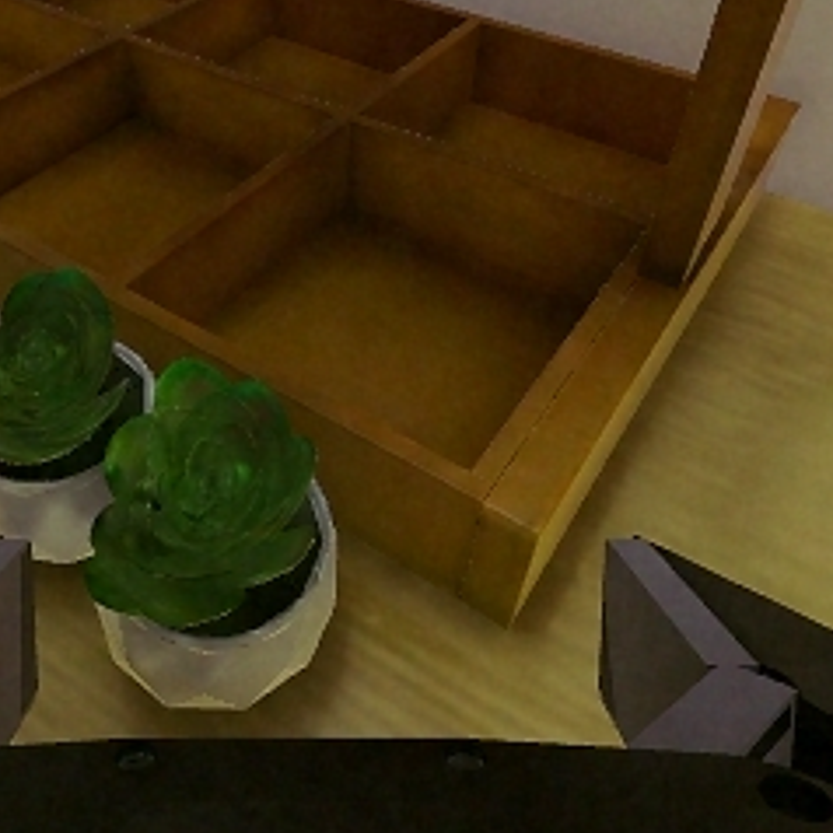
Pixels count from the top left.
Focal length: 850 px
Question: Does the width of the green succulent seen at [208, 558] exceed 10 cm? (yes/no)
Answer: No

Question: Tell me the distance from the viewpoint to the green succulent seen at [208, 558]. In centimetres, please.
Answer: 19.9 cm

